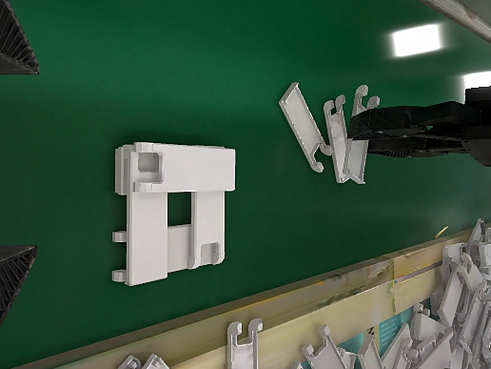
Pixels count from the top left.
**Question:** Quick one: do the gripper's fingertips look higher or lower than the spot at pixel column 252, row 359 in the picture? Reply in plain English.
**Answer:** In the picture, the gripper's fingertips appear higher than the spot at pixel column 252, row 359.

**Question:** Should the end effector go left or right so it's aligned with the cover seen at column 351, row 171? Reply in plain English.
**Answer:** Right.

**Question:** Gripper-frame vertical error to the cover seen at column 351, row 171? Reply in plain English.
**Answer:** Roughly 11 mm down.

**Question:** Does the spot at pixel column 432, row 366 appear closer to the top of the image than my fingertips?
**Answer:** No.

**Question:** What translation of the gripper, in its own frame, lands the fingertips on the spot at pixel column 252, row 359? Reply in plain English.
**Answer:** Move the gripper 99 mm right, 187 mm down and 272 mm forward.

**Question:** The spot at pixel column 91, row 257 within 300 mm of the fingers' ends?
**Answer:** Yes

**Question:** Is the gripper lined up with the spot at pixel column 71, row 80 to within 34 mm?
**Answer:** No

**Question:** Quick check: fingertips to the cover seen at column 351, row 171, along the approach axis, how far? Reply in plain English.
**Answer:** 351 mm more.

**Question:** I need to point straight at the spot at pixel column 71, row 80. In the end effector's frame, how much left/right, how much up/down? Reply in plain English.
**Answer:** In the gripper frame, pointing the fingers straight at the spot at pixel column 71, row 80 calls for a shift of 35 mm left and 59 mm up.

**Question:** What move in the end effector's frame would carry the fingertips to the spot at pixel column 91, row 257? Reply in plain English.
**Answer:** The hand-frame displacement from the fingertips to the spot at pixel column 91, row 257 is 23 mm left, 74 mm down and 165 mm forward.

